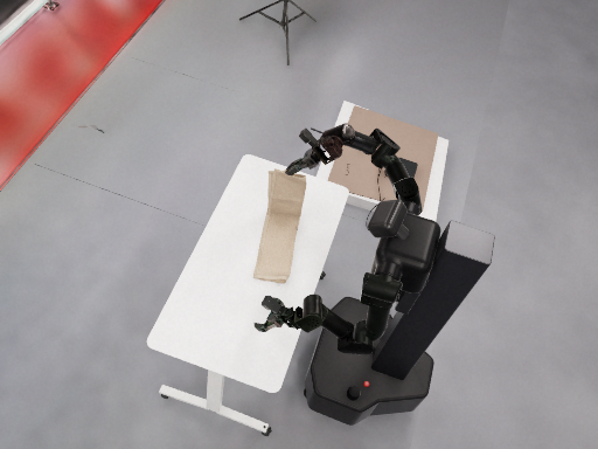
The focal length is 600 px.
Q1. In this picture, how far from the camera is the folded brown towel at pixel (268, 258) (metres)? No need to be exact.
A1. Close to 2.8m.

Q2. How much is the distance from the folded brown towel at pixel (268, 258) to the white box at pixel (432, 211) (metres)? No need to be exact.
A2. ~1.6m

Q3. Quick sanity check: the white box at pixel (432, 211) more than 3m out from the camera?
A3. Yes.

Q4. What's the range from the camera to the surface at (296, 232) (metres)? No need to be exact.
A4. The surface at (296, 232) sits about 2.9m away.

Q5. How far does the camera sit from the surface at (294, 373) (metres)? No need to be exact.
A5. Approximately 3.4m.

